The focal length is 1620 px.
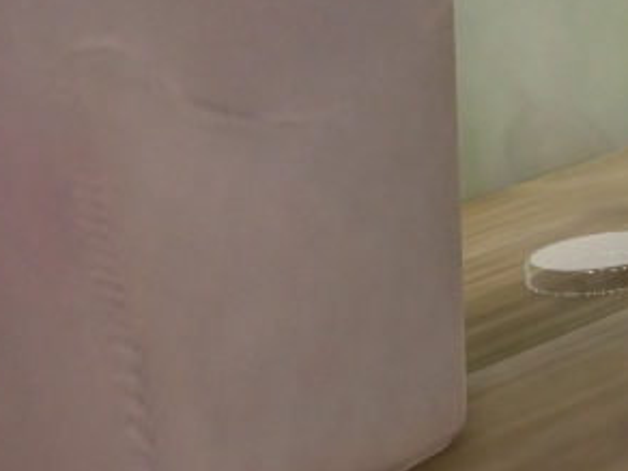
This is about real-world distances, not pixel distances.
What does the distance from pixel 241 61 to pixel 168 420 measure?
0.337ft

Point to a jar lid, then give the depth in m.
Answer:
[577,274], 0.700 m

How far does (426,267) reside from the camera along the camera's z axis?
20.62 inches

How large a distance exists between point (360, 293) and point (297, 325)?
1.11 inches

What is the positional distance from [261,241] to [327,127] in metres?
0.042

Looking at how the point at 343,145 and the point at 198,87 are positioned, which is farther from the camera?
the point at 343,145

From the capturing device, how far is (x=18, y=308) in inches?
17.38

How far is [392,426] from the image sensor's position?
51.7cm

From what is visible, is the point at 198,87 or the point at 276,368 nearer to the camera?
the point at 198,87

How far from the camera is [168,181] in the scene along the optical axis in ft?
1.447

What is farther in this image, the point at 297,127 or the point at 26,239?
the point at 297,127

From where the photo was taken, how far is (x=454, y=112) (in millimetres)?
533

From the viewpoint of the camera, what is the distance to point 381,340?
0.510m

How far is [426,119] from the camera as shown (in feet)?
1.694

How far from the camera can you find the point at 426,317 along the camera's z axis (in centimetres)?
52.6

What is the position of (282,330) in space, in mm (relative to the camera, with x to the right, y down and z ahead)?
(-9, 28, 477)

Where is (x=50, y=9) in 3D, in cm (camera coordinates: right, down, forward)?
(-6.8, -5.8, 41.6)

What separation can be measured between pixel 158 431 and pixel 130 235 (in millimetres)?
57
